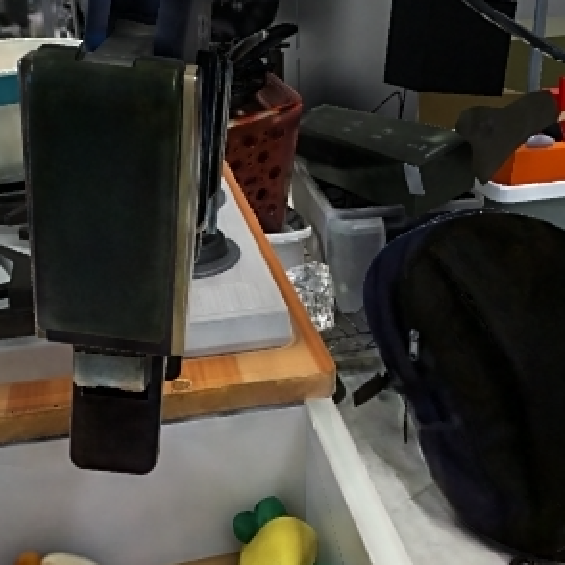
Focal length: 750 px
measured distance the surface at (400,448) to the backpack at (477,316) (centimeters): 27.9
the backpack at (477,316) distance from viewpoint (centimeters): 96.5
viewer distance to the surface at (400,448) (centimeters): 114.0
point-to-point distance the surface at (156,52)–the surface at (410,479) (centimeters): 100.7
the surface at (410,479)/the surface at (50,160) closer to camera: surface at (50,160)
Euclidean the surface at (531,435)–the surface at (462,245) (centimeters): 24.8
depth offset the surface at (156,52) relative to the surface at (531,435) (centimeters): -80.0
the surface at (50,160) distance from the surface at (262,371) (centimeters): 18.1
